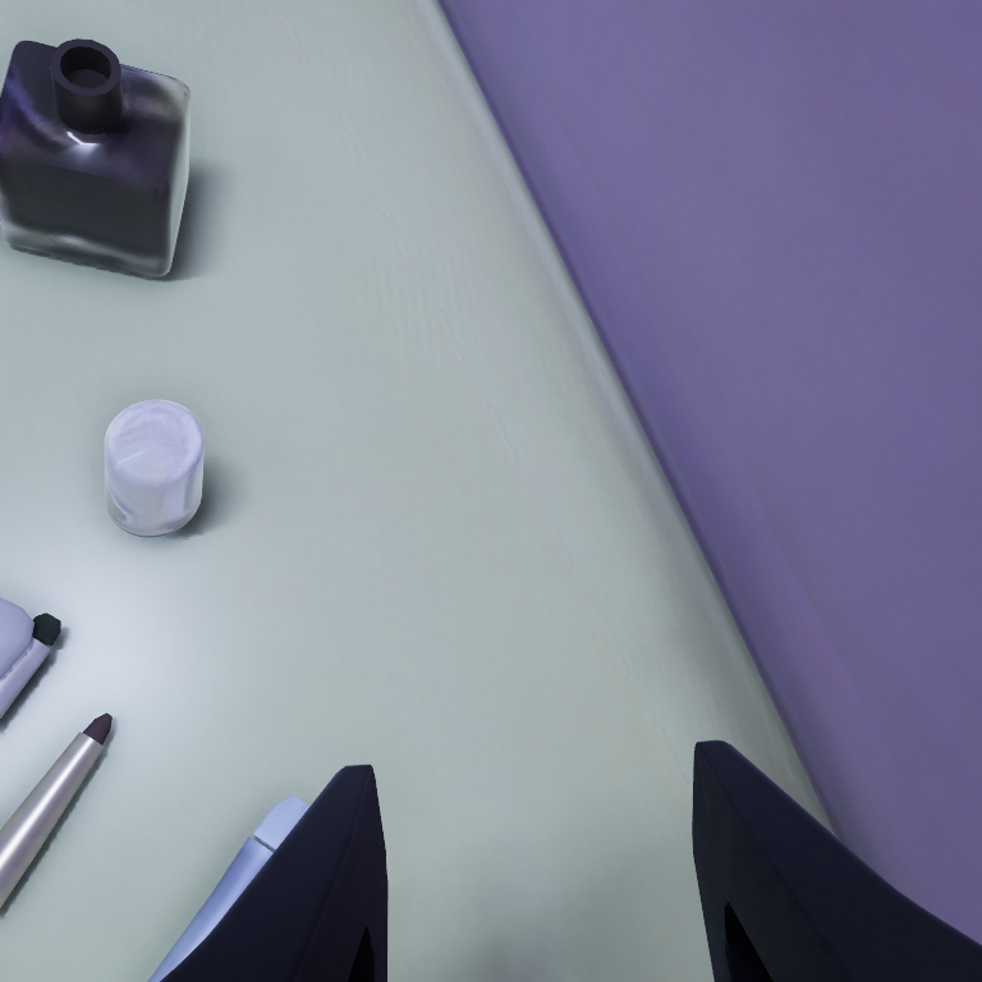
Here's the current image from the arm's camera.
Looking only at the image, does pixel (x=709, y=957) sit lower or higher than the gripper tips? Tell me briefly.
Pixel (x=709, y=957) is lower in the image.
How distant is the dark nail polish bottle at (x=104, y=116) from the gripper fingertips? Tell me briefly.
My estimate: 14.6 centimeters.
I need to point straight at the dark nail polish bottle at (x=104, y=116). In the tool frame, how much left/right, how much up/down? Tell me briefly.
The gripper should go 6.7 centimeters left and 4.2 centimeters up.
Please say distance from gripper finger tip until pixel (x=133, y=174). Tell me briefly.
About 14.2 centimeters straight-line.
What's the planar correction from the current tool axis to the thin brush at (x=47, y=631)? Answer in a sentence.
It's 7.9 centimeters left and 3.7 centimeters down in the gripper's frame.
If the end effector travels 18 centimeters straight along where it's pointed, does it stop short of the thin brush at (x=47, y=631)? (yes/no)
No
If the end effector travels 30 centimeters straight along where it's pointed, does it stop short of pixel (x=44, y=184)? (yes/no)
No
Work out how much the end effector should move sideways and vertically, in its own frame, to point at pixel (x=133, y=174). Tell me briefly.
The gripper should go 6.4 centimeters left and 3.3 centimeters up.
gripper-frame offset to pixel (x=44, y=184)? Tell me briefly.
Shift 8.0 centimeters left, 3.1 centimeters up and 12.3 centimeters forward.
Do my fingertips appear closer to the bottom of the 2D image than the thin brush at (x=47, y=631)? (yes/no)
Yes.
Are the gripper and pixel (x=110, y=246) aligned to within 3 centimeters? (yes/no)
No
